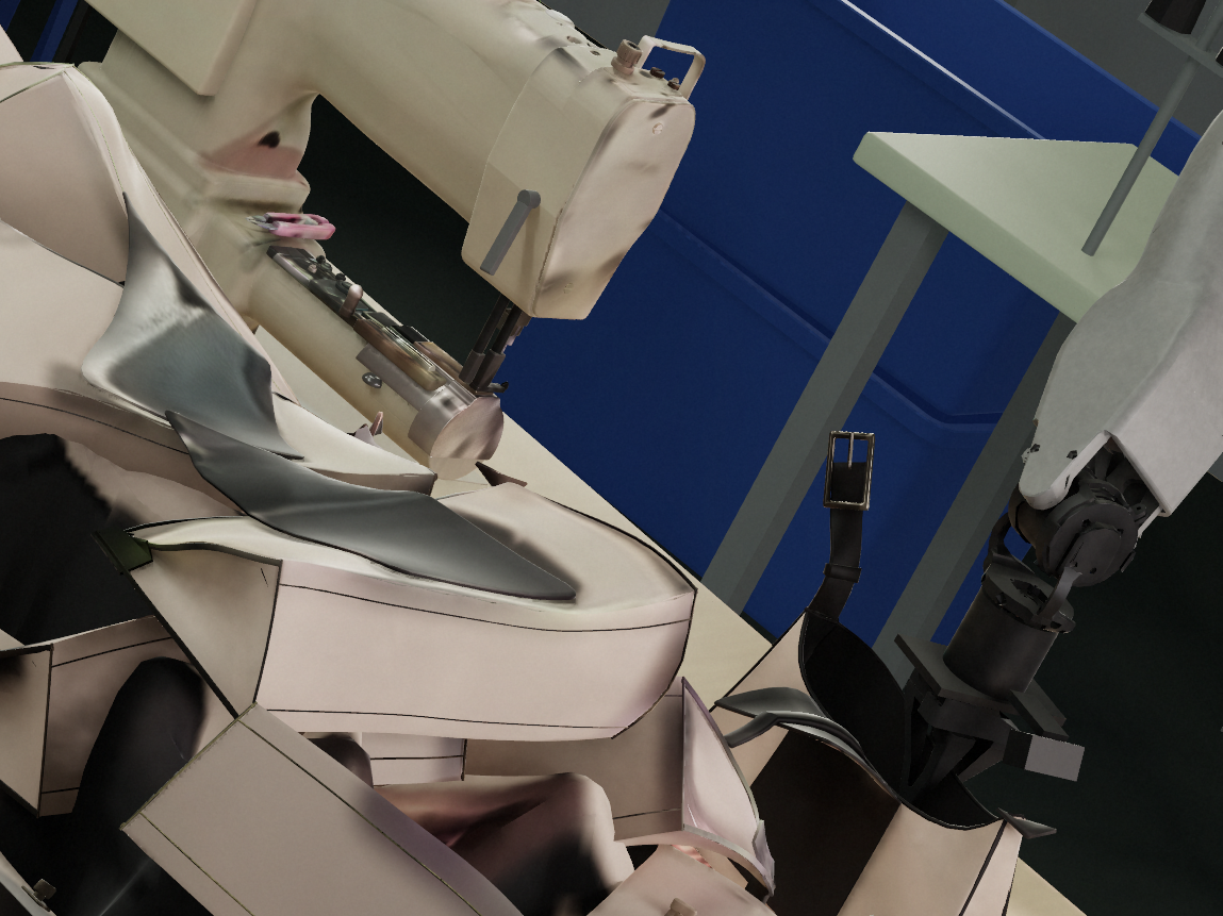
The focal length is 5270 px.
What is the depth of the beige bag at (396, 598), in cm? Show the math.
Actual size ≈ 32.9 cm
Endpoints: (101, 548), (686, 647)
Size in the image = √((686 - 101)² + (647 - 548)²) = 593 px
Distance from the camera = focal length · actual size / size in the image = 5270 · 32.9 / 593 = 292.4 cm
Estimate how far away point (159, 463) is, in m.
3.01
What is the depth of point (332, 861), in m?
2.67
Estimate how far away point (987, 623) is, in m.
3.32
